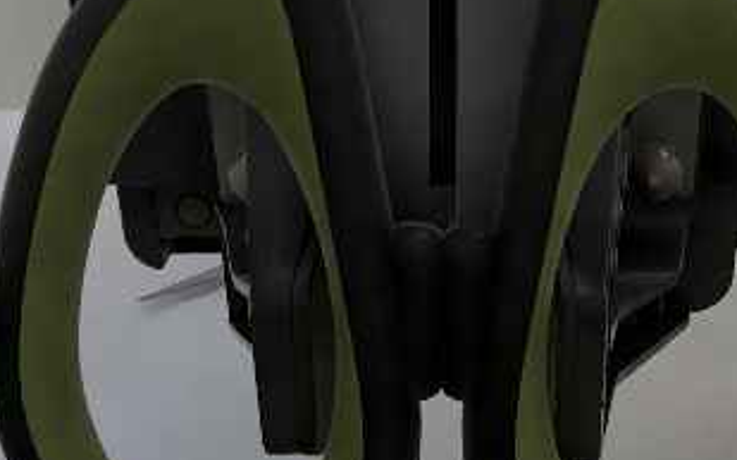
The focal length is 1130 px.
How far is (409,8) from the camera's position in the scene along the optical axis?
80 millimetres

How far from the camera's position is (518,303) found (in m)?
0.076

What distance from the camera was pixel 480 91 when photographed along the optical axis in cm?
7.9

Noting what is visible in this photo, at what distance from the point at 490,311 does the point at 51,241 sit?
30mm

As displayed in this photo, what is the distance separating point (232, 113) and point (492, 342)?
0.255 ft

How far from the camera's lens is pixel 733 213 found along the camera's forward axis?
0.504ft

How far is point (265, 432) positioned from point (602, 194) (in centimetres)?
3.1

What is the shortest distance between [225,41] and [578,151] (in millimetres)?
25

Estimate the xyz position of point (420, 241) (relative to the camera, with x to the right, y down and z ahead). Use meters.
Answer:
(0.004, 0.001, 0.079)

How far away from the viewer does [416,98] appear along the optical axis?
0.265ft

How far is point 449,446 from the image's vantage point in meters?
0.395

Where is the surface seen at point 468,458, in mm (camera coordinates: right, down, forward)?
(7, 16, 80)

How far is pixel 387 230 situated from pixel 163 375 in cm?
38.4

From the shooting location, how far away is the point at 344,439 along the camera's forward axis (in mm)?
79

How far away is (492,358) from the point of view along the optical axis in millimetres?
77

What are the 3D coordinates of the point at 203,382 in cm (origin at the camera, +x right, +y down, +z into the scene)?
(-6.3, 5.9, 44.4)

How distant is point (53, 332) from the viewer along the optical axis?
8.2 centimetres
